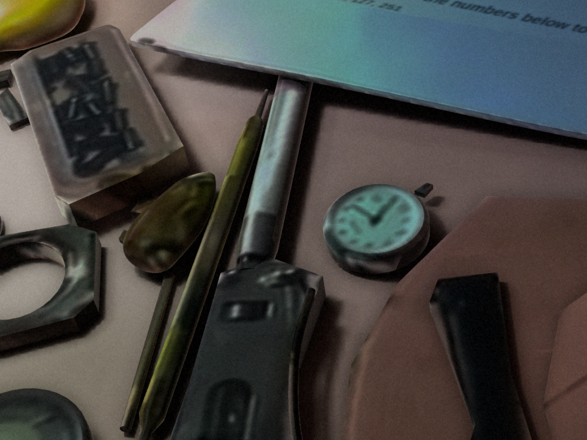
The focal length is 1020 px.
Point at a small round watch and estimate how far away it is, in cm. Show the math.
Location: (373, 222)
Edge pixels: (323, 230), (429, 227)
Size in pixels = √((429 - 323)² + (230 - 227)²) = 106 px
Actual size ≈ 2.5 cm
Distance = focal length × actual size / size in pixels = 1020 × 2.5 / 106 = 24.1 cm
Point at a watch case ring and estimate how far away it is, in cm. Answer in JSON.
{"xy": [86, 284], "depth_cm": 23.2}
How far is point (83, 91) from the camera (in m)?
0.273
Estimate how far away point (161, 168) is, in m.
0.252
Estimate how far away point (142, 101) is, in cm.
26.7
